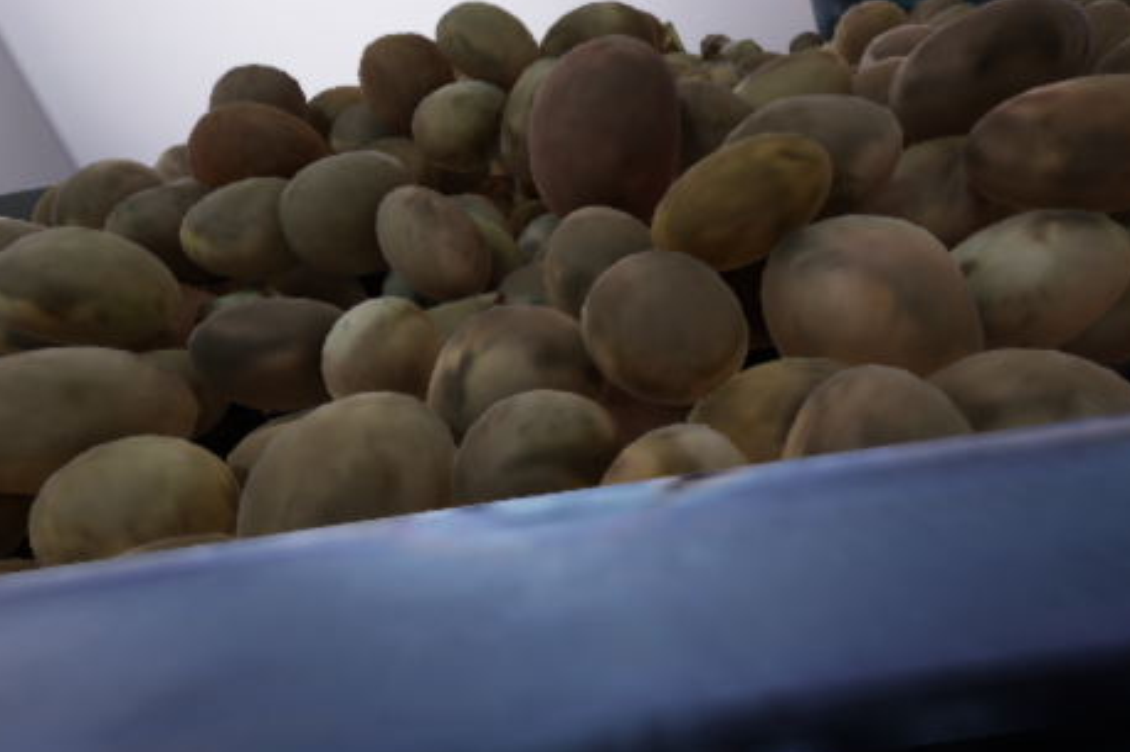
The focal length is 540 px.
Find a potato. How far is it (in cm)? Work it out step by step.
Position in the image: (583, 126)
Edges: (529, 123), (680, 132)
Size in pixels = √((680 - 529)² + (132 - 123)²) = 151 px
Actual size ≈ 4.3 cm
Distance = focal length × actual size / size in pixels = 540 × 4.3 / 151 = 15.4 cm
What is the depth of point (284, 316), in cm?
14.2
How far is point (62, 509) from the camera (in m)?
0.095
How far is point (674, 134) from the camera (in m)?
0.154
